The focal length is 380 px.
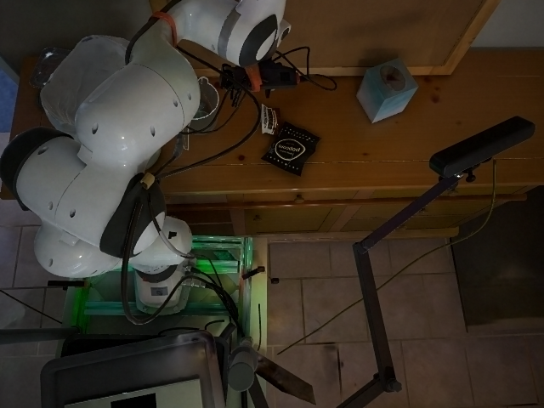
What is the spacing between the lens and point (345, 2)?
1004 mm

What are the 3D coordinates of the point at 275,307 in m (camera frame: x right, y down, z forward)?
(0.019, 0.506, 1.884)

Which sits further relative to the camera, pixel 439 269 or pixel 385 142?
pixel 439 269

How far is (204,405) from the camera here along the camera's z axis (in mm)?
893

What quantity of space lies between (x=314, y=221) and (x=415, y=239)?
641 millimetres

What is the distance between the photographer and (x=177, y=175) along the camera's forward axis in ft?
3.726

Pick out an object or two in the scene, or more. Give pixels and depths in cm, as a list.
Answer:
- black popcorn packet [292,160]: 112.1 cm
- snack packet [269,121]: 115.9 cm
- blue tissue box [398,82]: 119.3 cm

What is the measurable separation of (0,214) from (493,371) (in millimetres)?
2557

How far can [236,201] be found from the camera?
1.391 m

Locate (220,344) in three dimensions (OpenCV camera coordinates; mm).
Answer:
(-127, 348, 953)

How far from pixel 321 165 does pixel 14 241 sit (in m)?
1.650

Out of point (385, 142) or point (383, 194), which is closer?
point (385, 142)

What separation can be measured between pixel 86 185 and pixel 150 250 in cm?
33.2

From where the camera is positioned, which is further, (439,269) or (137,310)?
(439,269)

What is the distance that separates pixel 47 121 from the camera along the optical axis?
3.844 feet

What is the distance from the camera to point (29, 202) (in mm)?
485

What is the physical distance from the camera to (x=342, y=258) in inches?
77.47

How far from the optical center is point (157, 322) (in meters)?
1.134
